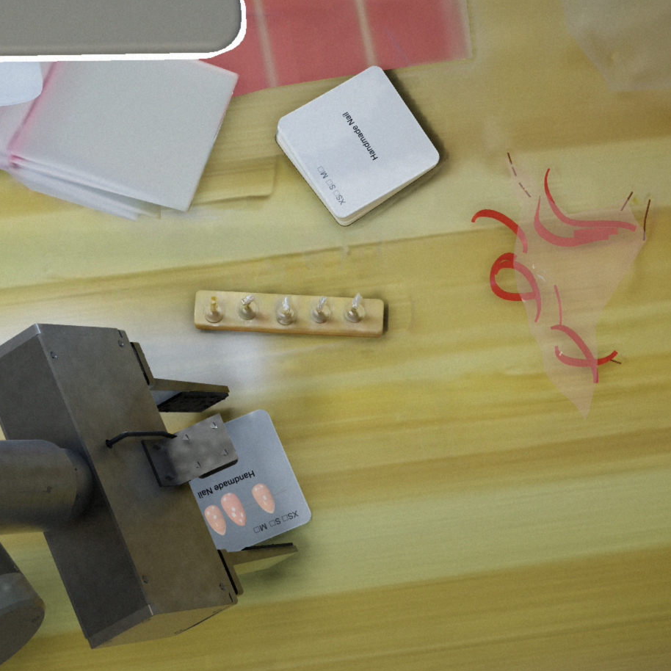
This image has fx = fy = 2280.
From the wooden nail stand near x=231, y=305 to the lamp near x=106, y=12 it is 0.32 meters.
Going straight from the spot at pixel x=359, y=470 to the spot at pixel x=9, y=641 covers 0.37 meters.
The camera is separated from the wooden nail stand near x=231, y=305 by 1.36 meters.
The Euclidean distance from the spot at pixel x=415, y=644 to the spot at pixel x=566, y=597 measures 0.09 meters.
